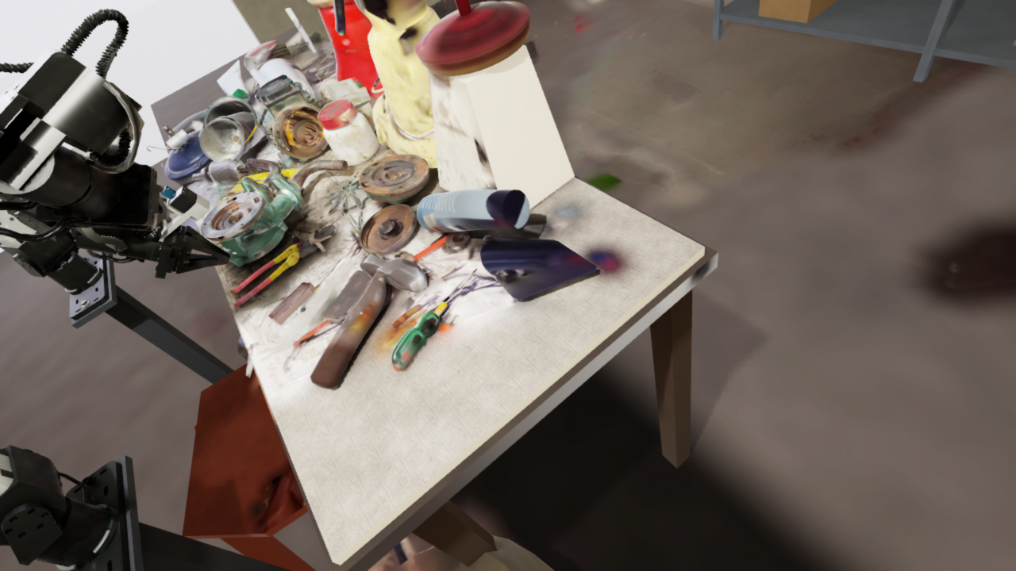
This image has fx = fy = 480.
The real width of the blue gas canister at <455, 208> is roughly 5.7 centimeters.
Of the pliers at <295, 254> and the hammer at <352, 330>, the shallower in depth is the hammer.
Given the blue gas canister at <455, 208> and the green pump housing at <252, 222>, the farther one from the lens is the green pump housing.
The hammer at <352, 330> and the pliers at <295, 254> sit about 26.1 centimeters from each other.
